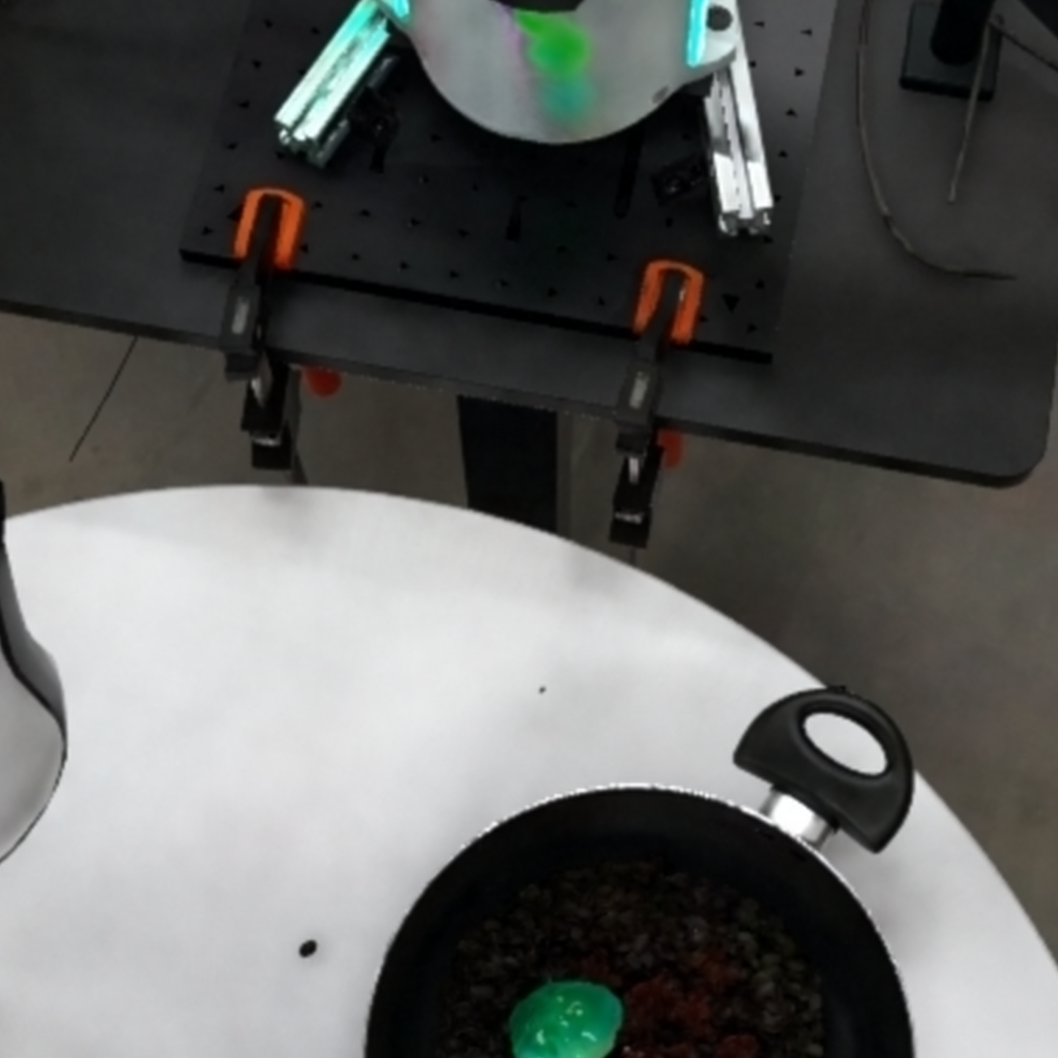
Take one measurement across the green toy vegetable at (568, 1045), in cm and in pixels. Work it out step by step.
Actual size ≈ 3.9 cm
Edge pixels: (526, 1034), (606, 1055)
Size in pixels = √((606 - 526)² + (1055 - 1034)²) = 83 px
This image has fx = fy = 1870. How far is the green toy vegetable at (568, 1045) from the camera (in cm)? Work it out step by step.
Depth = focal length × actual size / size in pixels = 1870 × 3.9 / 83 = 87.9 cm
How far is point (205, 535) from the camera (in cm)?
100.1
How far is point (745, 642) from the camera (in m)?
0.985
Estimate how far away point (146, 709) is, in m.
0.971
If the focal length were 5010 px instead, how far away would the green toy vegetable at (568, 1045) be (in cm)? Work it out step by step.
Depth = focal length × actual size / size in pixels = 5010 × 3.9 / 83 = 235.4 cm
